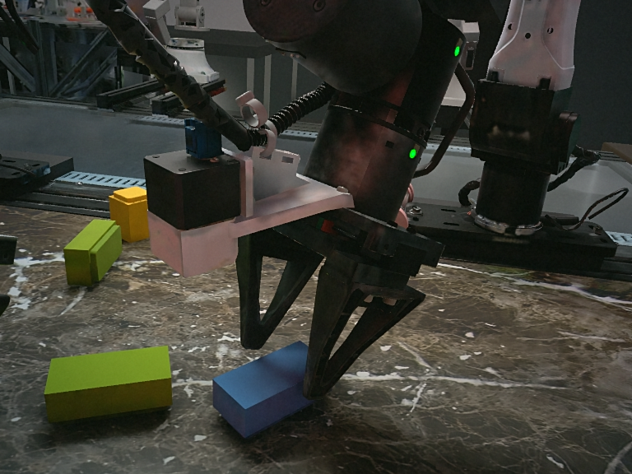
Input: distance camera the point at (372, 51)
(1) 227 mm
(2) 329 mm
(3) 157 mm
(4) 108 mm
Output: 1
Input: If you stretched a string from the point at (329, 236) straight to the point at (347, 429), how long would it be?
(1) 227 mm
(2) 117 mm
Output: 2
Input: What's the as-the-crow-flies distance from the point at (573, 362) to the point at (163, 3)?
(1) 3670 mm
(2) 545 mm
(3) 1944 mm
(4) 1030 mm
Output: 4
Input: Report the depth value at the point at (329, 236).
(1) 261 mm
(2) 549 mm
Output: 1
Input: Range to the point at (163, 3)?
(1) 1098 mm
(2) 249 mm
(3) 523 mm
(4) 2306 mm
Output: 1
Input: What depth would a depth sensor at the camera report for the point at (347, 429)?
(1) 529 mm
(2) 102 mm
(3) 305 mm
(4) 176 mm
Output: 3
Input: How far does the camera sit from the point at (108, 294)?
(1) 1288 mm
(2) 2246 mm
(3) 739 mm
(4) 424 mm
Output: 4
